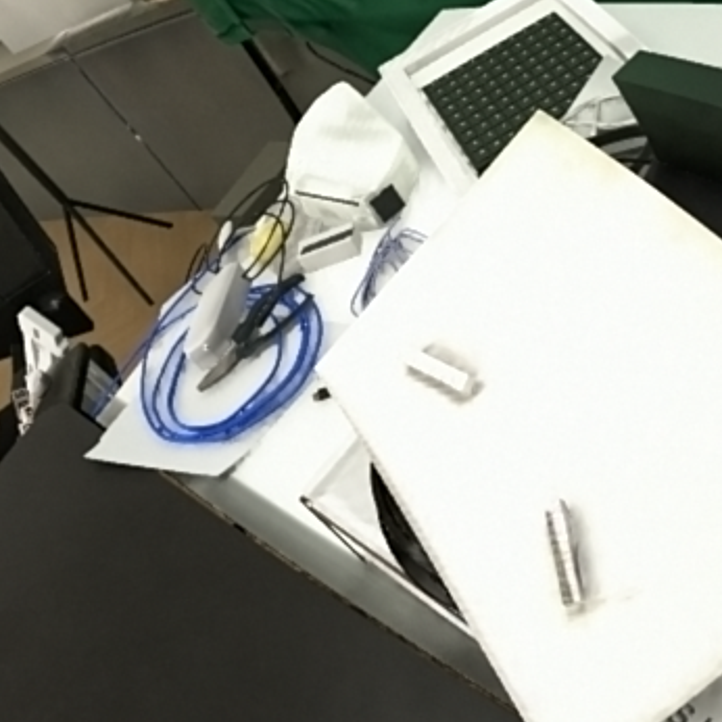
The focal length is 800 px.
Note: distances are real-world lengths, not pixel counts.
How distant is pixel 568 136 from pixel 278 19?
1307 mm

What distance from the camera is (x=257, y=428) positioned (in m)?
0.79

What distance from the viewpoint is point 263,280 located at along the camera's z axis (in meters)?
0.94

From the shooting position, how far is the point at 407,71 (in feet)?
3.05

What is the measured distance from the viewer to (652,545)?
1.087 feet

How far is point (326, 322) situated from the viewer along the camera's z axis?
0.83 meters

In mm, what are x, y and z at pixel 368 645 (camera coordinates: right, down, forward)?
(9, 204, 552)

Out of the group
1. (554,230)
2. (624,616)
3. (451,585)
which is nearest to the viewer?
(624,616)

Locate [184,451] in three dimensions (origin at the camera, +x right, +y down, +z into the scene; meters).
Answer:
(-0.178, 0.093, 0.796)

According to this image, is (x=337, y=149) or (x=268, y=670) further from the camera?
(x=337, y=149)

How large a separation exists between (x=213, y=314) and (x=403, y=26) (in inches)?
29.96

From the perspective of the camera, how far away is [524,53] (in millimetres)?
845

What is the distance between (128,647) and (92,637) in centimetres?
4.9

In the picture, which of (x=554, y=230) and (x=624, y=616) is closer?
(x=624, y=616)

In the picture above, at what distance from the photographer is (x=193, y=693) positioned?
590mm

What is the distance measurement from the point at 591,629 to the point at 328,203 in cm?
64.7

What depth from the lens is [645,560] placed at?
33.1 centimetres
